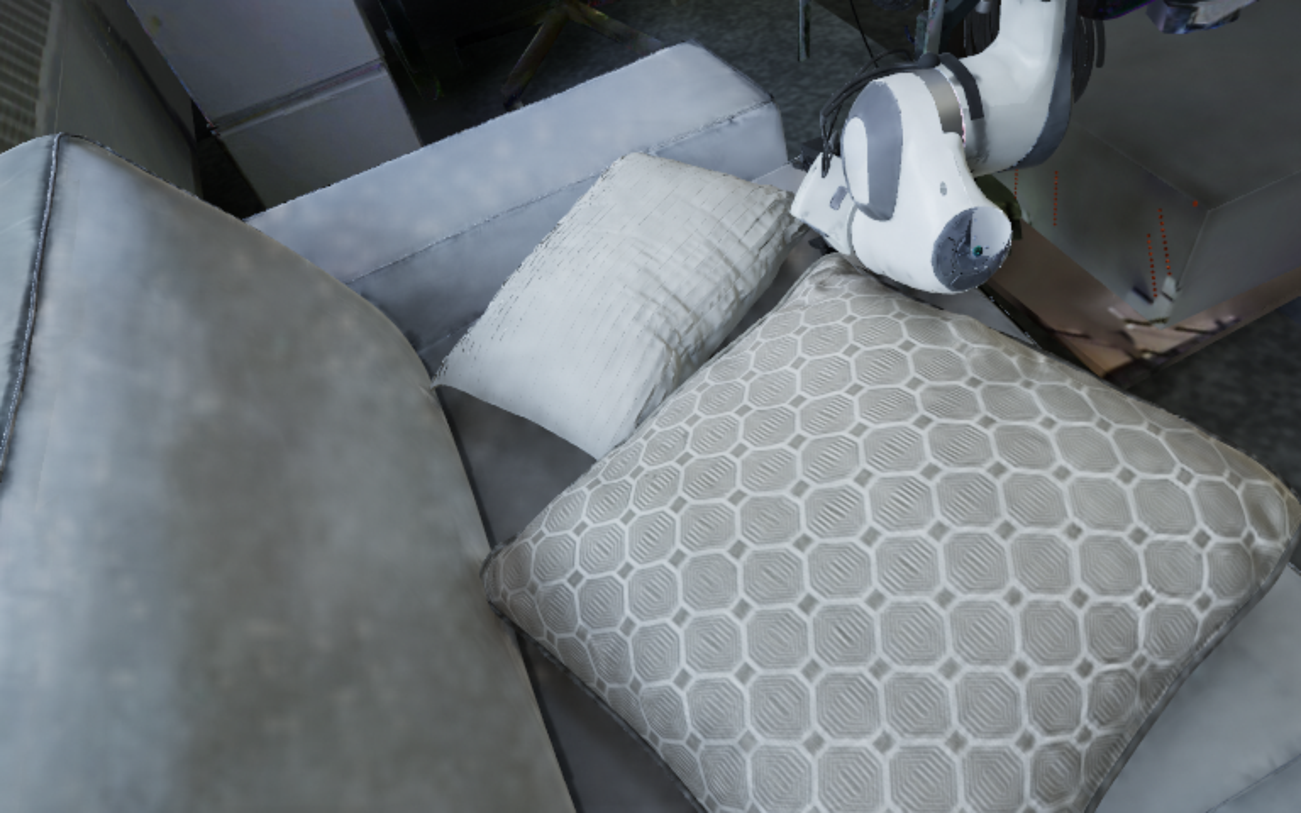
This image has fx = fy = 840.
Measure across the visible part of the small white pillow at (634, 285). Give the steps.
Real span ≈ 35.6 cm
Edges: (525, 416), (728, 174)
Apparent span = √((728 - 525)² + (416 - 174)²) = 316 px
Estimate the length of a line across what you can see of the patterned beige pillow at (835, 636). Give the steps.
Real span ≈ 45.6 cm
Edges: (682, 794), (1092, 374)
Apparent span = √((1092 - 682)² + (794 - 374)²) = 587 px
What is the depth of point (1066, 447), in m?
0.618
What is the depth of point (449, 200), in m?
1.113
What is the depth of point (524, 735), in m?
0.648
